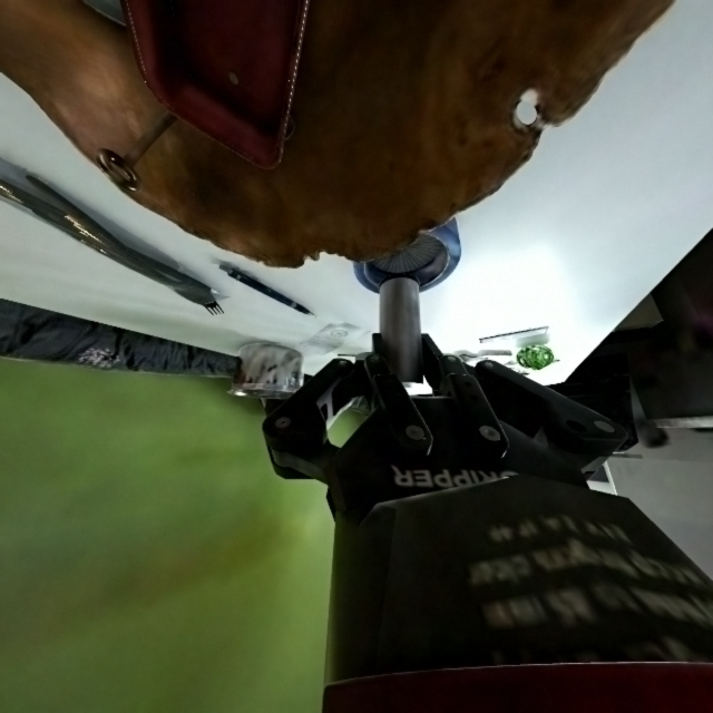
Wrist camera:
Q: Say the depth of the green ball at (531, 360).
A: 45.8 centimeters
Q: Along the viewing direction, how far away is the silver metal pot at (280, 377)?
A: 46.0 centimeters
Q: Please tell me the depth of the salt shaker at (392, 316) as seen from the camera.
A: 15.3 centimeters
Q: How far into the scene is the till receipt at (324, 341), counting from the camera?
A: 46.3 centimeters
